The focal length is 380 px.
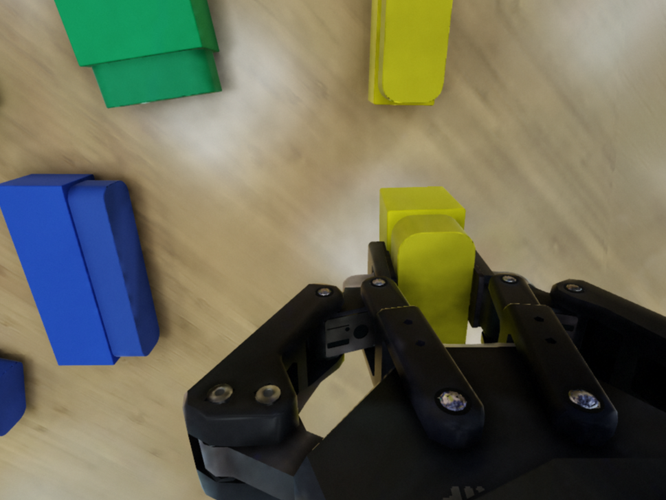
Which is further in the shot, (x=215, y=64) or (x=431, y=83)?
(x=215, y=64)

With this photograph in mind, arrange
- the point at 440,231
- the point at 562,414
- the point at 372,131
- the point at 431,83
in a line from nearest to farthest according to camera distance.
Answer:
the point at 562,414, the point at 440,231, the point at 431,83, the point at 372,131

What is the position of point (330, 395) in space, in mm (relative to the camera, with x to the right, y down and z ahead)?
(-2, 123, 322)

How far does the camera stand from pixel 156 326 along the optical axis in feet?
0.95

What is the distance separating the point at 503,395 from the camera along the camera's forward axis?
0.264 feet

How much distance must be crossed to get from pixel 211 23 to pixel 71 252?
0.16 m

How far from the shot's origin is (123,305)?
0.25 m

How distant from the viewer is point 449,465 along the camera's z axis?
66mm

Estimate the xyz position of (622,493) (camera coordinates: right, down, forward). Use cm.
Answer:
(2.9, 2.4, 3.6)

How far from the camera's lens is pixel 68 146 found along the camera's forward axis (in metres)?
0.24

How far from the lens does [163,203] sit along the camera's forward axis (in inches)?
10.07

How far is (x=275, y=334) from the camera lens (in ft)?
0.33

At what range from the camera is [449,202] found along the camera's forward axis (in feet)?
0.52

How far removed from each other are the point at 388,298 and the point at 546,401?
0.05 m

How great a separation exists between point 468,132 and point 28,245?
10.87 inches

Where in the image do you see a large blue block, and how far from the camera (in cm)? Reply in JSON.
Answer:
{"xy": [102, 287], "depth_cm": 24.7}

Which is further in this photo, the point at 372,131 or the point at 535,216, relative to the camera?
the point at 535,216

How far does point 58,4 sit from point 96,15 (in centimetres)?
1.7

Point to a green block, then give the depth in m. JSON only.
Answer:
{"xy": [149, 61], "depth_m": 0.194}
